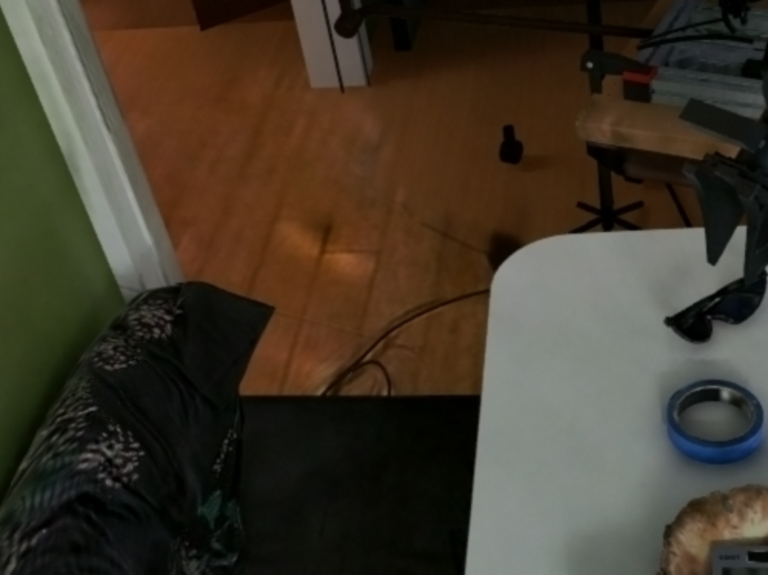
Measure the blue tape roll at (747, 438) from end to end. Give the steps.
True size ≈ 9.5 cm
Edge pixels: (666, 422), (763, 422)
Size in pixels = 763 - 666 = 97 px
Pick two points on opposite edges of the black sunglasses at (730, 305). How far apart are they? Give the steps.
True size ≈ 11.8 cm
Edge pixels: (677, 334), (766, 287)
Size in pixels = sqrt((766 - 677)^2 + (334 - 287)^2) = 101 px
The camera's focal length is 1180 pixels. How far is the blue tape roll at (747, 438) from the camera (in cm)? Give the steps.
Distance = focal length * true size / size in pixels = 1180 * 9.5 / 97 = 115.6 cm
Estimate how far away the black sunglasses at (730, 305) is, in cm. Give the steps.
Distance = focal length * true size / size in pixels = 1180 * 11.8 / 101 = 137.9 cm
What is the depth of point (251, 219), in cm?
289.7
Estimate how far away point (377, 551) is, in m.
1.415
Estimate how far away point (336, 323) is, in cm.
254.1
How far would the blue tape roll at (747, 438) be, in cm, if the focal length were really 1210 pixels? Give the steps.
Distance = focal length * true size / size in pixels = 1210 * 9.5 / 97 = 118.5 cm
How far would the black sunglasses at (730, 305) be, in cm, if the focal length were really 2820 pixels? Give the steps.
Distance = focal length * true size / size in pixels = 2820 * 11.8 / 101 = 329.5 cm
